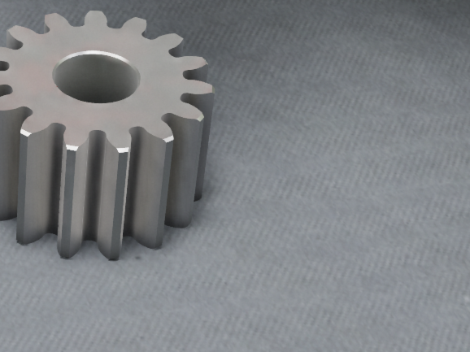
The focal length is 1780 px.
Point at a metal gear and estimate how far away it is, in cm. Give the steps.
Pixel: (89, 109)
Edges: (92, 240), (96, 10)
Size in pixels = √((96 − 92)² + (240 − 10)²) = 230 px
Physical size ≈ 4.4 cm
Distance from the camera = focal length × physical size / size in pixels = 1780 × 4.4 / 230 = 34.1 cm
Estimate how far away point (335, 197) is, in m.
0.34
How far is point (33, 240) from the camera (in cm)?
32.0
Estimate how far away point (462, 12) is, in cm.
39.2
